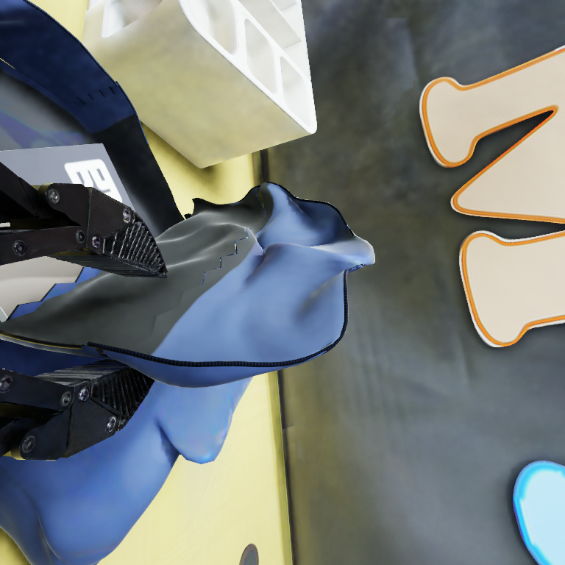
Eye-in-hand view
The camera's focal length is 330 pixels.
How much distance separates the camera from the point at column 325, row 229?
0.283m.
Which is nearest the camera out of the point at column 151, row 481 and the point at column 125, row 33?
The point at column 151, row 481.
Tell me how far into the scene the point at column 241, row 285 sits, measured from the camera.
0.230m.
